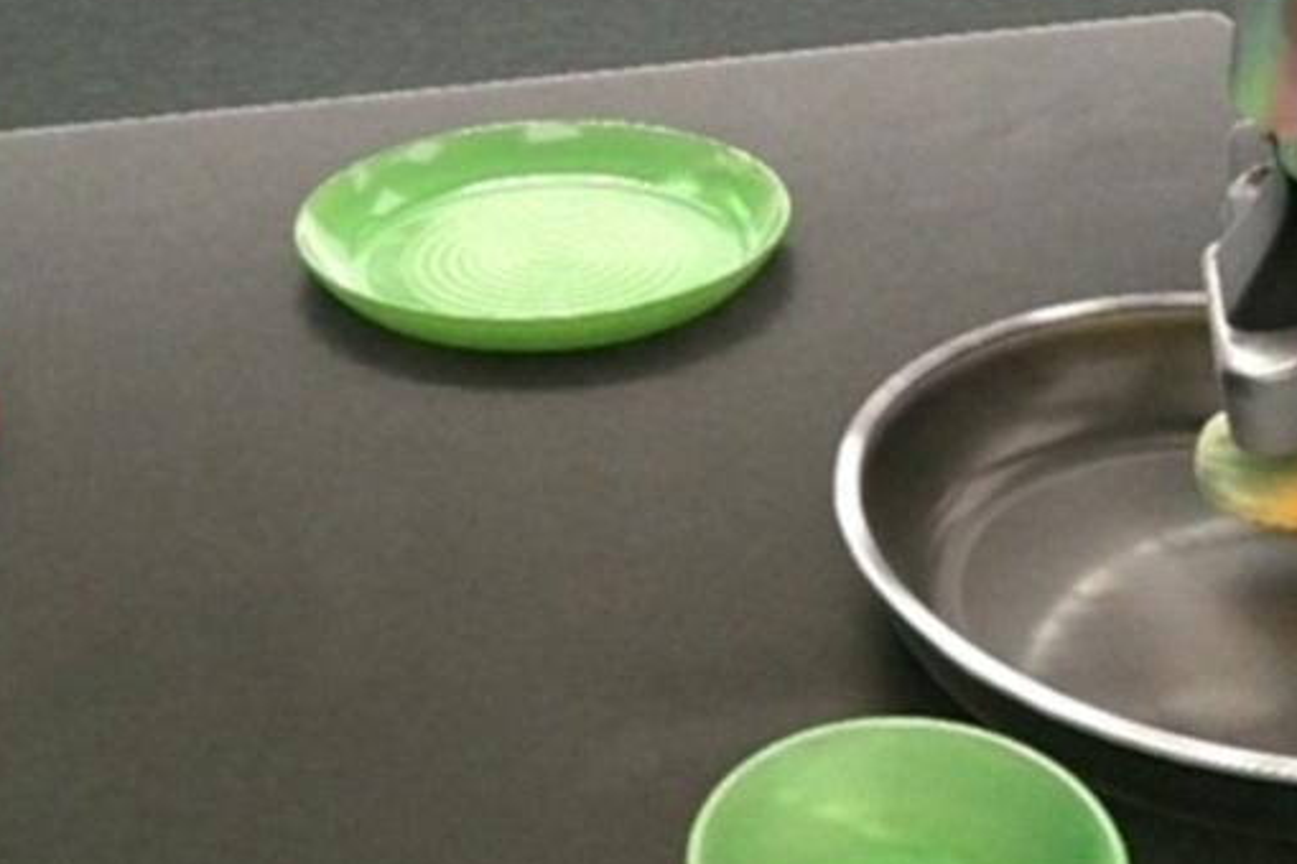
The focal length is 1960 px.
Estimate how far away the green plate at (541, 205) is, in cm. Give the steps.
True size: about 18.4 cm
Edge pixels: (296, 235), (781, 235)
Size in the image = 781 - 296 = 485 px
Depth = focal length * true size / size in the image = 1960 * 18.4 / 485 = 74.4 cm
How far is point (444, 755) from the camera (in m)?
0.491
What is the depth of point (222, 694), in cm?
51.5
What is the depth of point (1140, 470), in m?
0.605
